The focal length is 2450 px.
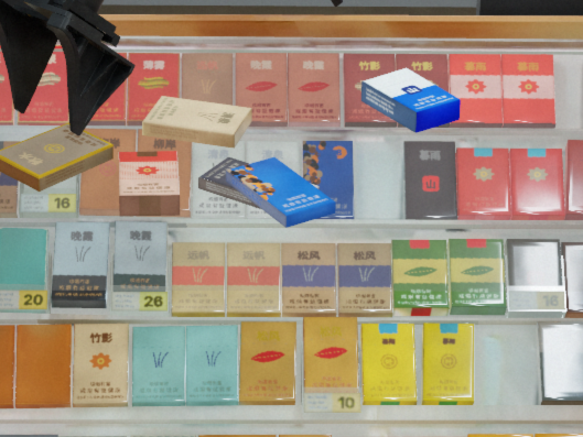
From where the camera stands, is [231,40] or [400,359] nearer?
[400,359]

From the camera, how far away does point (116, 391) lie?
239.6 centimetres

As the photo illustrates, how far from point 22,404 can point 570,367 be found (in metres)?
0.54

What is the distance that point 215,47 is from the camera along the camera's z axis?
8.497 feet

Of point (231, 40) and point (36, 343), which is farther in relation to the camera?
point (231, 40)

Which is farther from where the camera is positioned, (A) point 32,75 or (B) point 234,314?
(B) point 234,314

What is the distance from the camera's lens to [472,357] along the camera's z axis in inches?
95.42

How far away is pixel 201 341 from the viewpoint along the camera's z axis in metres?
2.42

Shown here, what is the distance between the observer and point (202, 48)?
8.494ft

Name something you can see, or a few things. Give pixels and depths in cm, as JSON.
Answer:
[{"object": "gold edged cigarette pack", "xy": [81, 155], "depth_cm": 222.4}, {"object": "aqua cigarette pack", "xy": [218, 356], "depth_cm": 241.6}, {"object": "yellow cigarette pack", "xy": [455, 375], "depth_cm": 241.4}, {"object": "orange cigarette pack", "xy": [45, 353], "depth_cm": 241.1}]

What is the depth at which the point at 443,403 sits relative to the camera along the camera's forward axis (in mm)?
2410

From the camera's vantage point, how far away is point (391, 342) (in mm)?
2428

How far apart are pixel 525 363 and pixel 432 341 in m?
0.10

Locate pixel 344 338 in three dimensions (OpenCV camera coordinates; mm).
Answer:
(52, 119, 2426)

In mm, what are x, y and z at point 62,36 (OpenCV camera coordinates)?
(-199, -158, 2120)

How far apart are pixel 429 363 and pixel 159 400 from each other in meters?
0.27

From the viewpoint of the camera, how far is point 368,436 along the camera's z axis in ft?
7.89

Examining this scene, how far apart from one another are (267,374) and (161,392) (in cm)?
10.5
